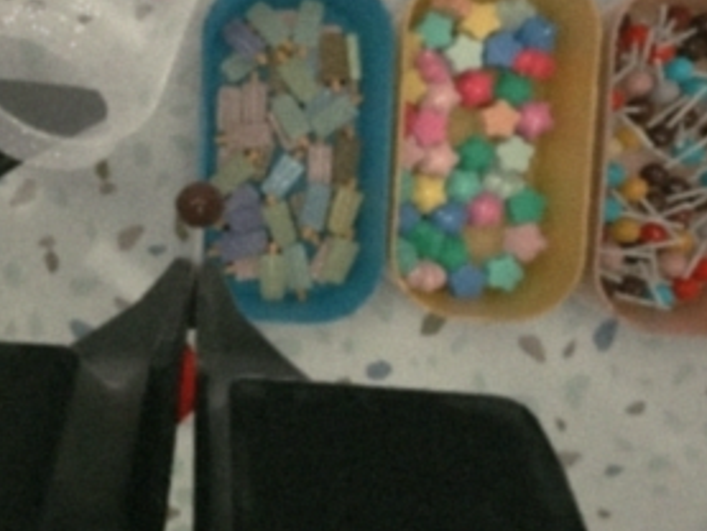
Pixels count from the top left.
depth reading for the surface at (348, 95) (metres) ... 0.32
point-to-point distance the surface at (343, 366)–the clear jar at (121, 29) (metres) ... 0.27
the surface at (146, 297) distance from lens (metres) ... 0.11
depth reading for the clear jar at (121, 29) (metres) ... 0.13
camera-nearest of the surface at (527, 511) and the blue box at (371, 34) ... surface at (527, 511)
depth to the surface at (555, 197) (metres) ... 0.35
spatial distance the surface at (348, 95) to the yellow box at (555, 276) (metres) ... 0.15
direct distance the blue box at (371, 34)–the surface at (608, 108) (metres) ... 0.13
